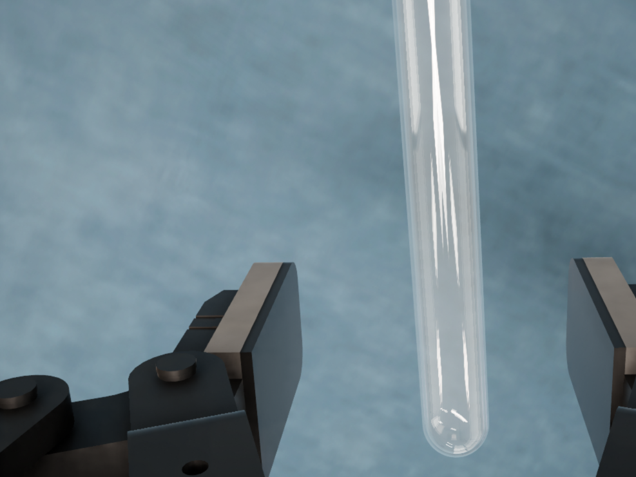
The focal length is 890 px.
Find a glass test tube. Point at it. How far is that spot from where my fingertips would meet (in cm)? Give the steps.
Where the fingertips would meet: at (432, 320), depth: about 15.4 cm
Glass test tube: at (446, 75), depth: about 22.0 cm
Ahead = object depth - fingertip depth = 22.0 - 15.4 = 6.6 cm
Right of the fingertips: about 0.5 cm
Down from the fingertips: about -5.3 cm
Distance = sqrt(ahead^2 + right^2 + down^2) = sqrt(6.6^2 + 0.5^2 + (-5.3)^2) = 8.5 cm
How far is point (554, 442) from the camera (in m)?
0.276
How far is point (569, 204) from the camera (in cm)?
25.1
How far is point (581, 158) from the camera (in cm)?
24.6
